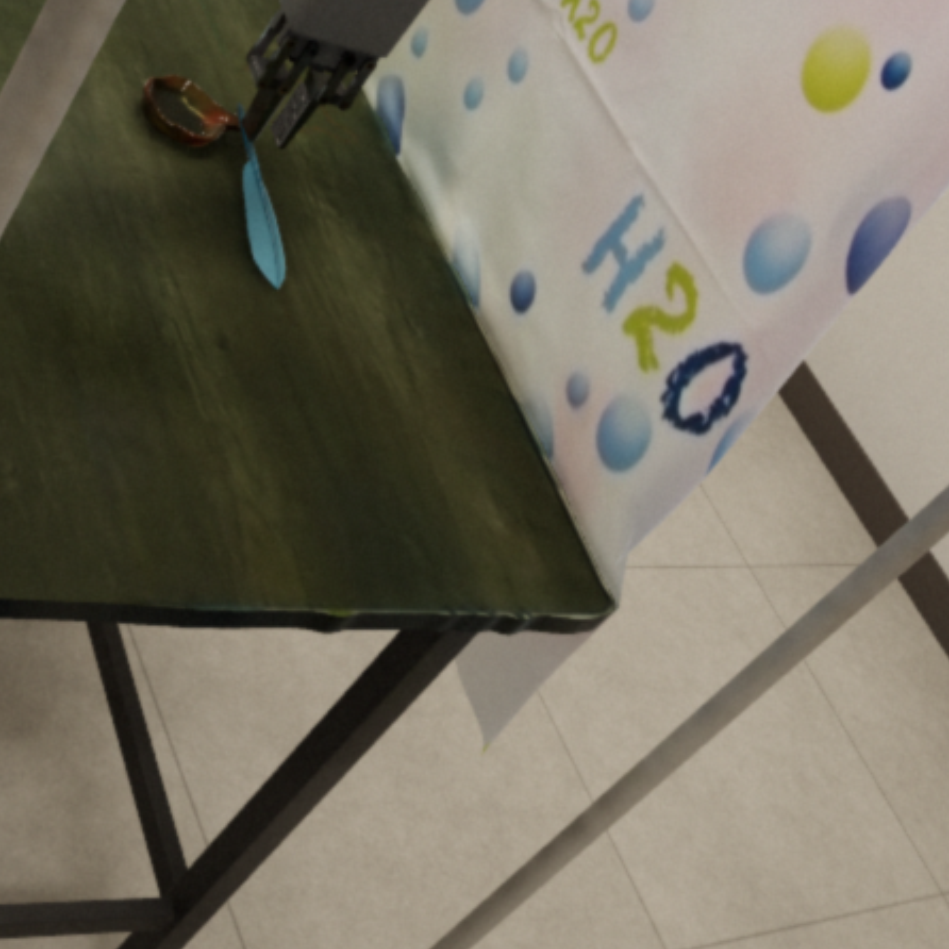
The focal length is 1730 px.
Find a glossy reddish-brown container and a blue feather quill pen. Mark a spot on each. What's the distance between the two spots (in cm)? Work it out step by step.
Glossy reddish-brown container: at (181, 122), depth ≈ 142.1 cm
Blue feather quill pen: at (260, 220), depth ≈ 139.1 cm
Difference across the image ≈ 10.8 cm
Depth difference = 142.1 - 139.1 = 3.0 cm
Distance = √(difference across the image² + depth difference²) = √(10.8² + 3.0²) = 11.2 cm
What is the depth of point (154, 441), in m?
1.171
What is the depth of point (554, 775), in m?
2.284
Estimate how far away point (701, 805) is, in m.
2.401
